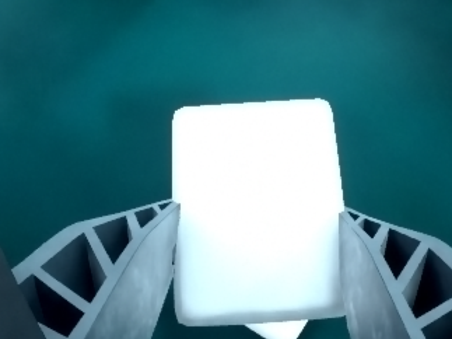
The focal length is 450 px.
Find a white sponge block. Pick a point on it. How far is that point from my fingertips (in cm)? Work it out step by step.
Where the fingertips would meet: pixel (259, 206), depth ~ 12.1 cm
White sponge block: pixel (232, 271), depth ~ 10.2 cm
Ahead = object depth - fingertip depth = 10.2 - 12.1 = -1.9 cm
Right of the fingertips ~ -0.6 cm
Down from the fingertips ~ 1.3 cm
Distance = sqrt(ahead**2 + right**2 + down**2) = sqrt((-1.9)**2 + (-0.6)**2 + 1.3**2) = 2.4 cm
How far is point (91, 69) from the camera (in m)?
0.203
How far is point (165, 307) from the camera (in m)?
0.164
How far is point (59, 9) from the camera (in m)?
0.217
